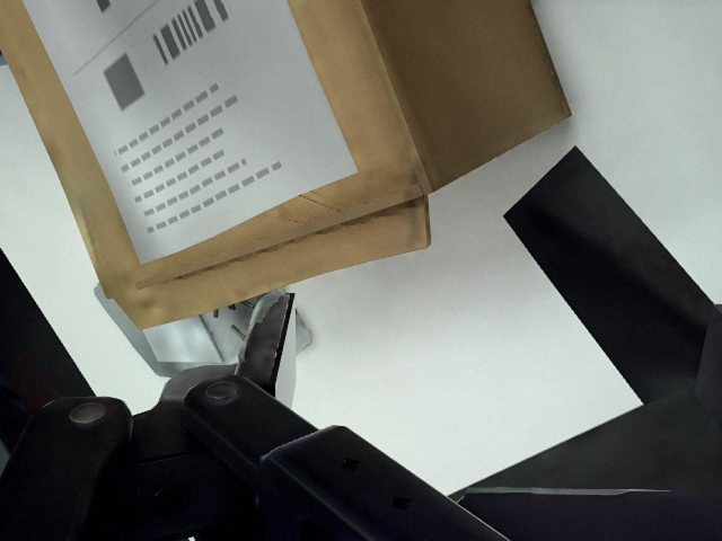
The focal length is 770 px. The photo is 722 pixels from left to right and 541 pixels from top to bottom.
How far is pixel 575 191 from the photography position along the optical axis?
0.342m

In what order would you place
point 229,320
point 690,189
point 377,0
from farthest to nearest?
point 229,320, point 690,189, point 377,0

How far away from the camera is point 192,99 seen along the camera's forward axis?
310mm

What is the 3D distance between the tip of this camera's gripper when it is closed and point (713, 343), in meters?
0.046

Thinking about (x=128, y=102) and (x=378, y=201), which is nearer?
(x=378, y=201)

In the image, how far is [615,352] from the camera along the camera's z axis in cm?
35.8

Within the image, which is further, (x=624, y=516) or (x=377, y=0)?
(x=377, y=0)

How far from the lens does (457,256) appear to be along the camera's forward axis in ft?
1.306

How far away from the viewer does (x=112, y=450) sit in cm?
10.3

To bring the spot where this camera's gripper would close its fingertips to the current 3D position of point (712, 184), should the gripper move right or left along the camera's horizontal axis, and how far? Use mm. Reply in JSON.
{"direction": "right", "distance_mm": 110}

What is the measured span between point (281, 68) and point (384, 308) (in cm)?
20.1

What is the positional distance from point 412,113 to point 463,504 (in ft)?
0.568

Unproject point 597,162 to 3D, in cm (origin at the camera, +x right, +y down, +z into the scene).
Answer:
(10.2, -4.7, 33.1)

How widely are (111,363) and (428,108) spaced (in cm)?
52.5

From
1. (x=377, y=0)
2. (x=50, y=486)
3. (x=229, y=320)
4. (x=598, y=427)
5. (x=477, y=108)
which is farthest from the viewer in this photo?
(x=598, y=427)

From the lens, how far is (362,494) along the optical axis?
0.086 m

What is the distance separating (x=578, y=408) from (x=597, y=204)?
0.108 metres

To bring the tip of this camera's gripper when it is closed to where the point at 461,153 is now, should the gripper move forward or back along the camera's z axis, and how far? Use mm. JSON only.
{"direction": "forward", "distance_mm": 93}

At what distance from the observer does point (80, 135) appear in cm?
38.1

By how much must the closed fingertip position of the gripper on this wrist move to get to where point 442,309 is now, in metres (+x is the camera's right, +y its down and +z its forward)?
(0.016, 0.011, 0.244)

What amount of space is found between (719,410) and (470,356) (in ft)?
0.866

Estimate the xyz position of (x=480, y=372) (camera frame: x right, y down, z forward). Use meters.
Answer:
(0.065, 0.055, 0.416)

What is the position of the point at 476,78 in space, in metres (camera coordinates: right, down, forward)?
(0.043, -0.071, 0.283)

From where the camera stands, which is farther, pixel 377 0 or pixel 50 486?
pixel 377 0

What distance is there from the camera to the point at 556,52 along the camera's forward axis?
326mm

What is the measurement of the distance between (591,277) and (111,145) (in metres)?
0.235

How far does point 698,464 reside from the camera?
1.214 metres
